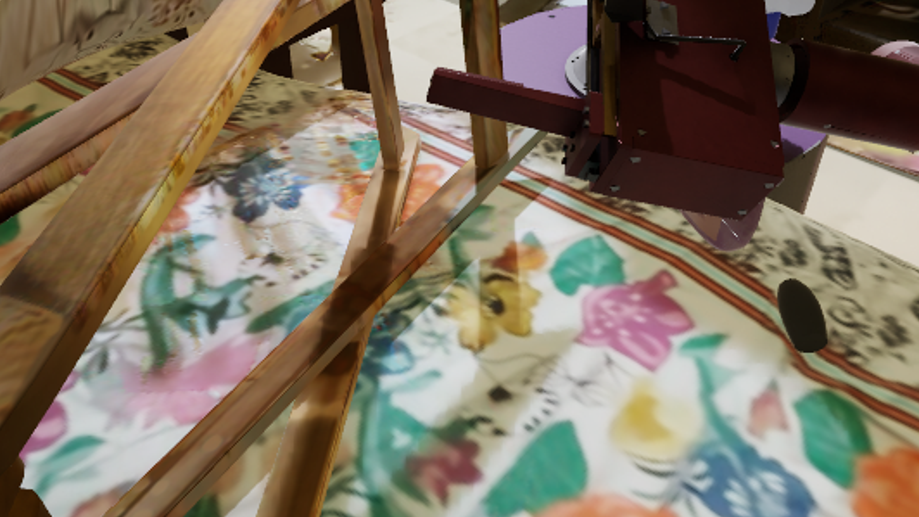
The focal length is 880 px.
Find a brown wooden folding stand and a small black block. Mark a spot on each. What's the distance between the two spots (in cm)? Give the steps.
Brown wooden folding stand: pixel (73, 277), depth ≈ 31.0 cm
Small black block: pixel (811, 315), depth ≈ 67.8 cm
Difference across the image ≈ 40.8 cm
Depth difference = 67.8 - 31.0 = 36.8 cm
Distance = sqrt(difference across the image^2 + depth difference^2) = sqrt(40.8^2 + 36.8^2) = 54.9 cm
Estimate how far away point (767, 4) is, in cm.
65.3
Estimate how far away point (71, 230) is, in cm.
33.3
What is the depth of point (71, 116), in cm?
43.8
